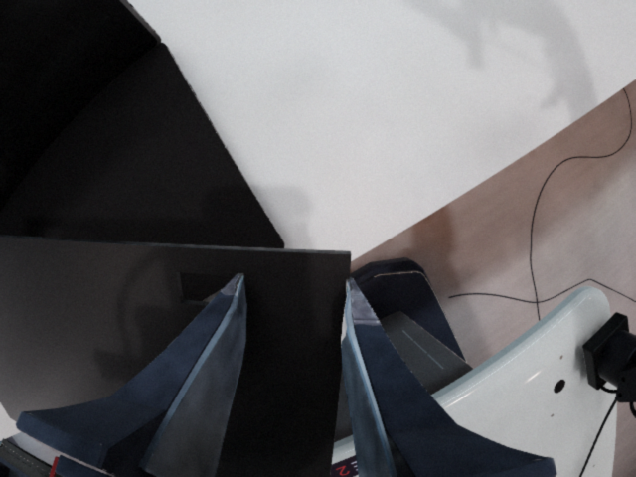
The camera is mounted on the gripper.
lens-to-spot at (298, 434) distance:
5.2 inches
the spot at (486, 406) or the spot at (57, 469) nearer camera:
The spot at (57, 469)
distance from camera to the spot at (355, 416):
3.3 inches
nearer the camera, the spot at (155, 292) or the spot at (535, 390):
The spot at (155, 292)
measured depth of the spot at (592, 159):
37.8 inches
